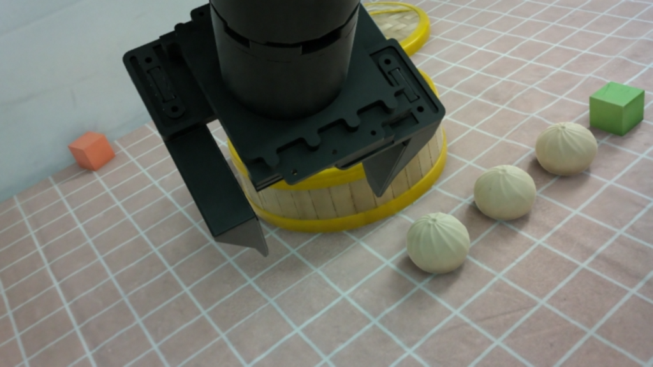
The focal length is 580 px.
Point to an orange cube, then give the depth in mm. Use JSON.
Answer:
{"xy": [97, 153], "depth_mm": 740}

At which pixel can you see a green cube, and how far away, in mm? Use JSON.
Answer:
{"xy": [625, 107], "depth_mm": 531}

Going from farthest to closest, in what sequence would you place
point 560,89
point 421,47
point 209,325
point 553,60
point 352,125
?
point 421,47
point 553,60
point 560,89
point 209,325
point 352,125

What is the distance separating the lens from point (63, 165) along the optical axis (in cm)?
78.0

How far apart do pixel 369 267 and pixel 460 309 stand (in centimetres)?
8.9

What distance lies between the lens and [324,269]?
499 mm

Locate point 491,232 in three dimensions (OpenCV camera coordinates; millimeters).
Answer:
(139, 41, 489)

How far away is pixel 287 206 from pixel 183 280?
0.118 metres

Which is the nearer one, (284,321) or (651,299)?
(651,299)

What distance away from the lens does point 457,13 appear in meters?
0.859

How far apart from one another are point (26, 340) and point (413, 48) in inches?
22.38

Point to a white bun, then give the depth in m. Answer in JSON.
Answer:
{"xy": [560, 147], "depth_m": 0.507}

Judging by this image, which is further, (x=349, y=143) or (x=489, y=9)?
(x=489, y=9)

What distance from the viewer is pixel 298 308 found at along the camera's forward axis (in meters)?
0.474

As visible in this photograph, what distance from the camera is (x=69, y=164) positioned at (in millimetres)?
784

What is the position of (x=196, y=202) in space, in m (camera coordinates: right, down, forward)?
(-0.058, 0.008, 0.260)

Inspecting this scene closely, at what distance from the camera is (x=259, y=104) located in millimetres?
242

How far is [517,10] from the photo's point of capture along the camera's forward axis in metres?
0.816

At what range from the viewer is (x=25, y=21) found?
2.271 ft

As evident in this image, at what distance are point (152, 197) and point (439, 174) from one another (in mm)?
325
